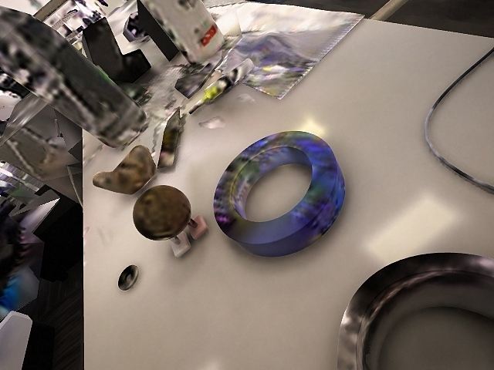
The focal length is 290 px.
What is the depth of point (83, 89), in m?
0.428
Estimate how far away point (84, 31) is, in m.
0.584
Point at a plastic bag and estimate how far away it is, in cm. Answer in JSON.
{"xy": [285, 31], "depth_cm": 43.1}
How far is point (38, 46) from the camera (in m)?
0.384
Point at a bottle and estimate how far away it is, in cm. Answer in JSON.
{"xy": [65, 80], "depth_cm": 41.2}
